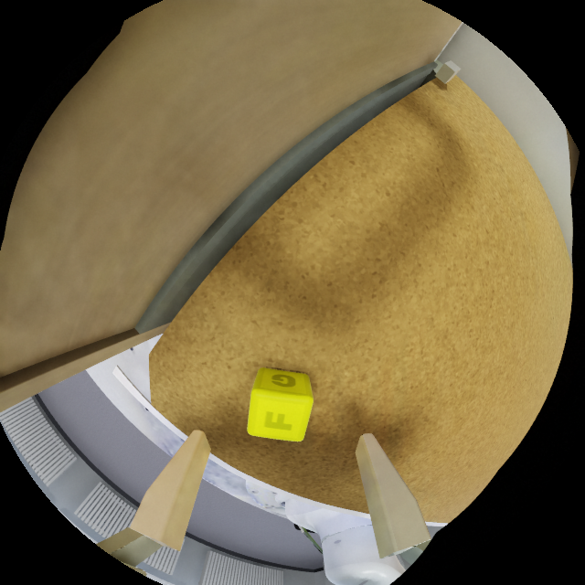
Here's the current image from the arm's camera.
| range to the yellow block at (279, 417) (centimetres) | 10.7 |
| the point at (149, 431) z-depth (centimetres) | 35.8 |
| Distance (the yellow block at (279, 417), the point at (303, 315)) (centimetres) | 6.3 |
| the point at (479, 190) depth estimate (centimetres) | 13.3 |
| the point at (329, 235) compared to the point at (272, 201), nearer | point at (329, 235) |
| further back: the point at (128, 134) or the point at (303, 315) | point at (303, 315) |
